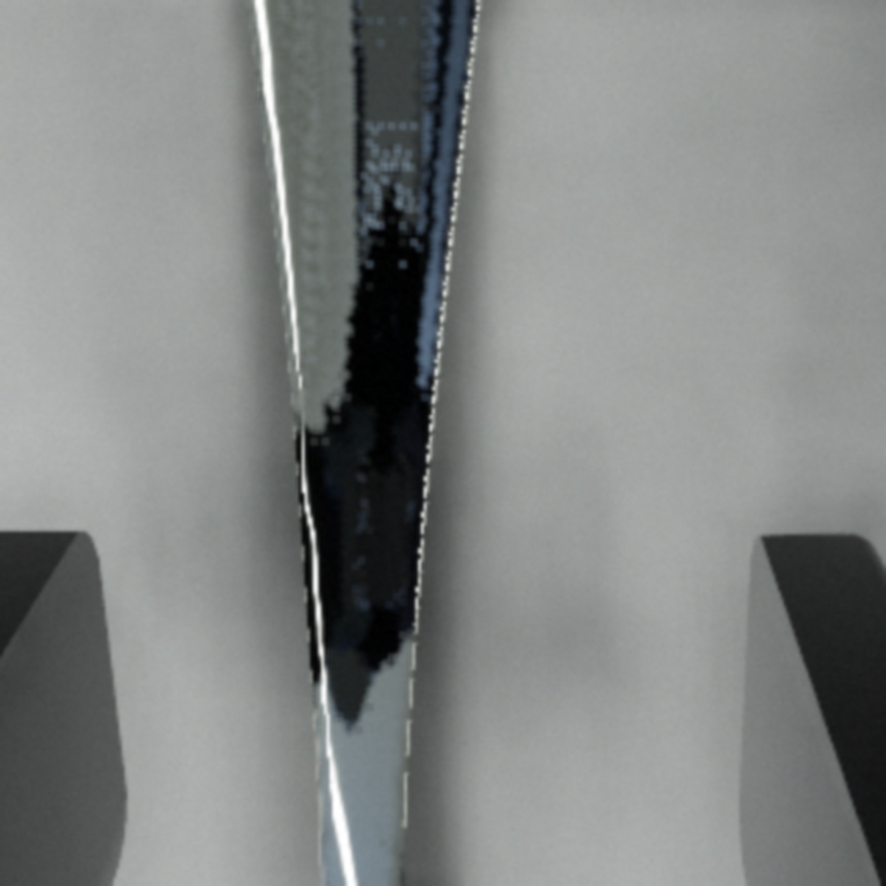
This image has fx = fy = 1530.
- lateral and vertical TCP move to the silver spoon: Left by 0.004 m, up by 0.011 m.
- finger alignment to point (865, 366): Right by 0.028 m, up by 0.013 m.
- TCP delta to point (568, 397): Right by 0.009 m, up by 0.011 m, forward by 0.015 m.
- TCP to the silver spoon along tool axis: 0.008 m.
